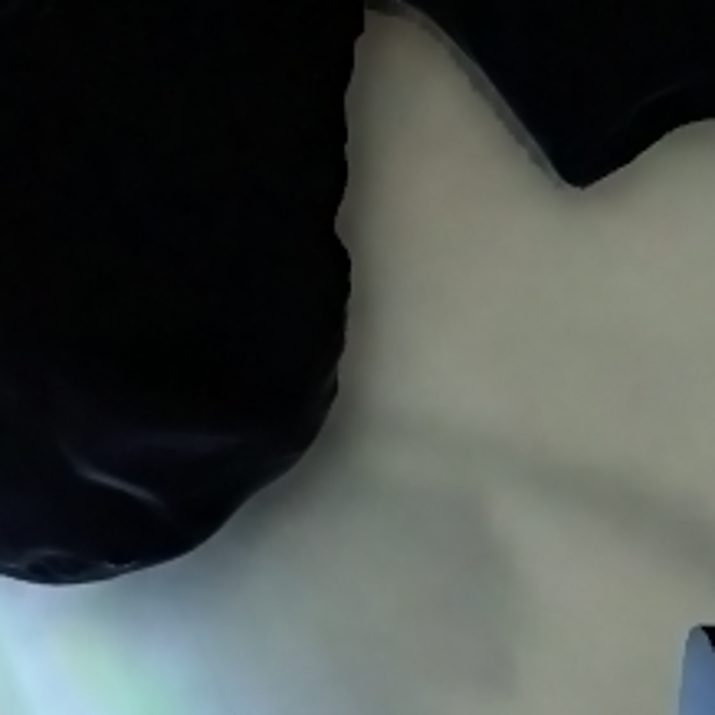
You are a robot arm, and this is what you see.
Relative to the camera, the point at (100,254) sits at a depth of 23.6 cm.
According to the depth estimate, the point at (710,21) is 19.1 cm from the camera.
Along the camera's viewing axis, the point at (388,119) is 24.5 cm out.
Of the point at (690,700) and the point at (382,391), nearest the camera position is the point at (690,700).
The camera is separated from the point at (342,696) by 30.0 cm.
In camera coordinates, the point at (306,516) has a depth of 29.0 cm.
